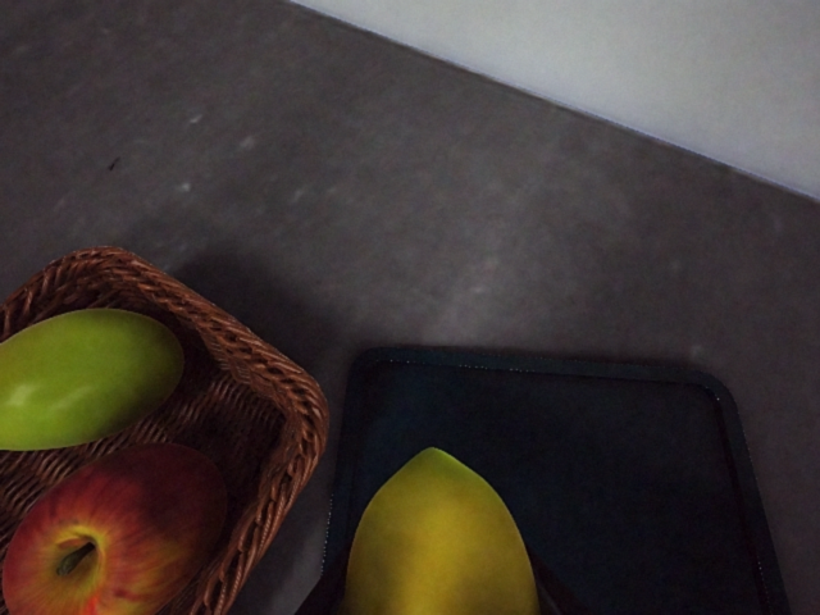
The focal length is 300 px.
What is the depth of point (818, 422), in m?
0.209
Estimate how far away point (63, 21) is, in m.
0.344
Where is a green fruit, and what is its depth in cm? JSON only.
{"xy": [95, 387], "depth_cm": 14.6}
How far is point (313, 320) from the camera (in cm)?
23.2
